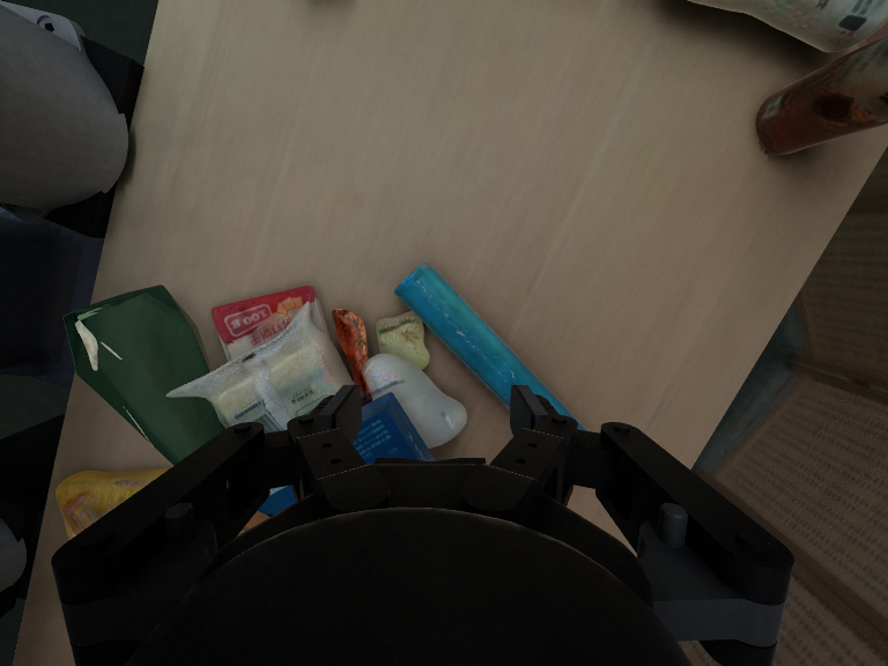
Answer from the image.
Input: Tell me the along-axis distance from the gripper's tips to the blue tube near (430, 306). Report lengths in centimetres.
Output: Counting only the direction the gripper points, the blue tube near (430, 306) is ahead of the jaw tips by 18 cm.
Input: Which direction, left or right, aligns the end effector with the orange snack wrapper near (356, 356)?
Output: To grasp the orange snack wrapper near (356, 356), the jaws have to slide left.
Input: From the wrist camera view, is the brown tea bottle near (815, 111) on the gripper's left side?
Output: No.
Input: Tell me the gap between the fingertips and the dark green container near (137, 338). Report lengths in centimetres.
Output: The separation between the fingertips and the dark green container near (137, 338) measures 30 cm.
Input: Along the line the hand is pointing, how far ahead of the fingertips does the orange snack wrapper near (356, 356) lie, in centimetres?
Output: Looking down the gripper's axis, the fingertips are behind the orange snack wrapper near (356, 356) by 19 cm.
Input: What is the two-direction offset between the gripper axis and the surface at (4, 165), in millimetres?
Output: The alignment correction needed for the surface at (4, 165) in the end effector's frame is 340 mm left and 140 mm up.
